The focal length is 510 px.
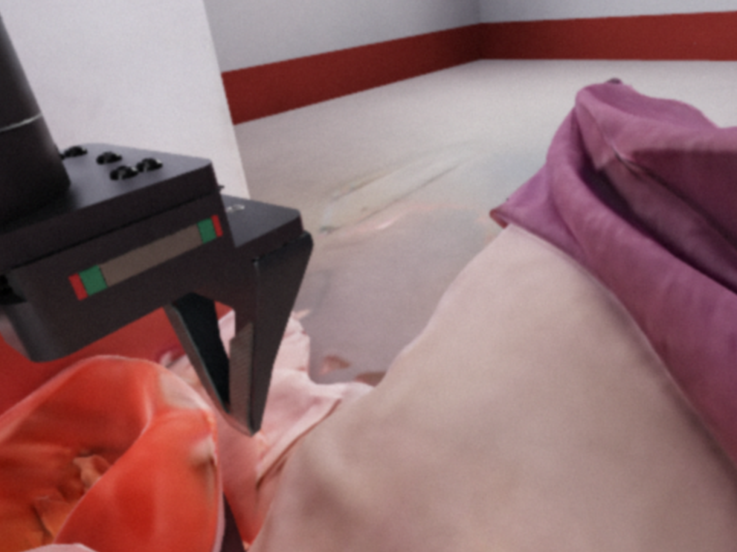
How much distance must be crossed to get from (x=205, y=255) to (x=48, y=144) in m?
0.04

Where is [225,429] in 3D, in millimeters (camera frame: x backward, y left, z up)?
(-490, 134, -144)

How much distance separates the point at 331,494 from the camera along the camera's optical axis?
308mm

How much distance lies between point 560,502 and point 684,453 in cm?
5.3

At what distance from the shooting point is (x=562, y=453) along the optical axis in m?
0.22

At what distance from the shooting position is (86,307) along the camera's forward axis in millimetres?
104

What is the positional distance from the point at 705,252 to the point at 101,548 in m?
0.37

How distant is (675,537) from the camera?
0.597 feet

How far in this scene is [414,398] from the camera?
28.8 centimetres

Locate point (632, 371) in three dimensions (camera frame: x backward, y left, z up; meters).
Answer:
(-0.230, -0.123, -0.044)

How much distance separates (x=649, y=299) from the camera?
21.5cm

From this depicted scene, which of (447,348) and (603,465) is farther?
(447,348)

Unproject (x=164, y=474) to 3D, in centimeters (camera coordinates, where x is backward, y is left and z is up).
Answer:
(-34.9, 13.5, -13.2)

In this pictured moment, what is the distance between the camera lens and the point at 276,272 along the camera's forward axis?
141 mm

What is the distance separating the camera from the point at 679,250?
23.2 cm

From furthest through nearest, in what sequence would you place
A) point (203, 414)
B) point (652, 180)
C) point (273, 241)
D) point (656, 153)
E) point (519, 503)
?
point (203, 414) > point (652, 180) > point (656, 153) > point (519, 503) > point (273, 241)

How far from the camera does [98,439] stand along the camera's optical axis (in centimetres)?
47.9

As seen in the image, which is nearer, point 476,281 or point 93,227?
point 93,227

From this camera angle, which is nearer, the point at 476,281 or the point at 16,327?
the point at 16,327

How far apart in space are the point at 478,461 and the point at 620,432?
6.4 cm

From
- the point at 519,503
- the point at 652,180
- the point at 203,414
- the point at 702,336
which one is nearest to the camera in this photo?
the point at 702,336

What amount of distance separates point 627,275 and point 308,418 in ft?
1.09

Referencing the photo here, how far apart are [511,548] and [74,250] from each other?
0.674 ft
